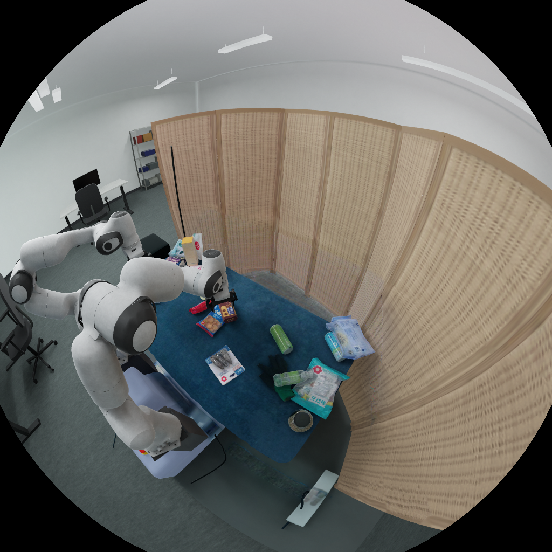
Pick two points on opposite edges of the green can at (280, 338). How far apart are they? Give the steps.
Physical size ≈ 15.3 cm
Edge pixels: (273, 325), (289, 353)
Apparent size = √((289 − 273)² + (353 − 325)²) = 32 px
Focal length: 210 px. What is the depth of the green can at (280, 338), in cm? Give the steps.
Distance = focal length × physical size ÷ apparent size = 210 × 15.3 ÷ 32 = 100.4 cm
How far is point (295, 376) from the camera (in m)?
0.773
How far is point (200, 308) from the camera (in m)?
1.057
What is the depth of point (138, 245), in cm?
69.4
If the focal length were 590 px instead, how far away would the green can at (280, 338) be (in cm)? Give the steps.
Distance = focal length × physical size ÷ apparent size = 590 × 15.3 ÷ 32 = 282.1 cm
